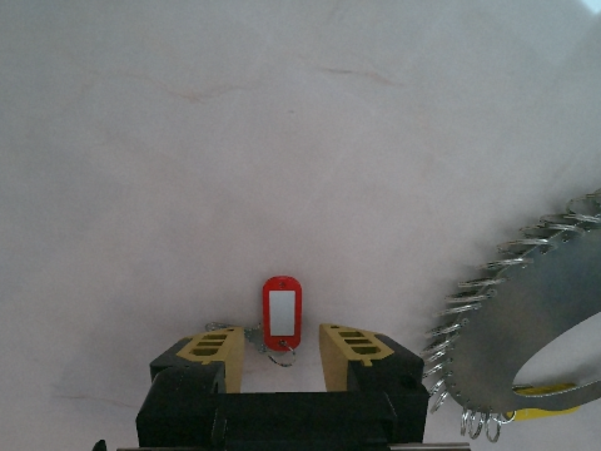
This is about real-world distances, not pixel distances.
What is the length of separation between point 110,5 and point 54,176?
0.258ft

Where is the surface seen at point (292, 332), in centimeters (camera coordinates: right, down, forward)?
(-0.6, 6.2, 18.9)

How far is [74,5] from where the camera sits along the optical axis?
0.116m

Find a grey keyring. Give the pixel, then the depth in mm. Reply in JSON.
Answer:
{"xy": [561, 288], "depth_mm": 179}

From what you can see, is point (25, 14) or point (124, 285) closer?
point (25, 14)

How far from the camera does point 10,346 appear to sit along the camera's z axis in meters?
0.187

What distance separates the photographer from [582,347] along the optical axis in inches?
8.50

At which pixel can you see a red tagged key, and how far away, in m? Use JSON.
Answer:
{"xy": [278, 306], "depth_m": 0.181}

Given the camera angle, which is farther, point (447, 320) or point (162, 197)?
point (447, 320)

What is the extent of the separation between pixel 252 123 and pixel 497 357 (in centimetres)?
18.8

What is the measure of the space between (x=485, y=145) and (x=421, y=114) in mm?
34

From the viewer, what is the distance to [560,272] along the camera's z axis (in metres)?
0.175

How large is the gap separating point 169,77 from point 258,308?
0.126 metres

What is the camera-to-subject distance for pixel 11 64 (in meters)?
0.122

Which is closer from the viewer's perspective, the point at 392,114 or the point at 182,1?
the point at 182,1

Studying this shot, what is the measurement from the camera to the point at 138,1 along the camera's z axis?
117 mm

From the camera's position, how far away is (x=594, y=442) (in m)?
0.263

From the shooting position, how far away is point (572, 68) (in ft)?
0.466

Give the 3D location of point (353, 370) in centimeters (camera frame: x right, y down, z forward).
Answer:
(1.7, 4.8, 11.1)
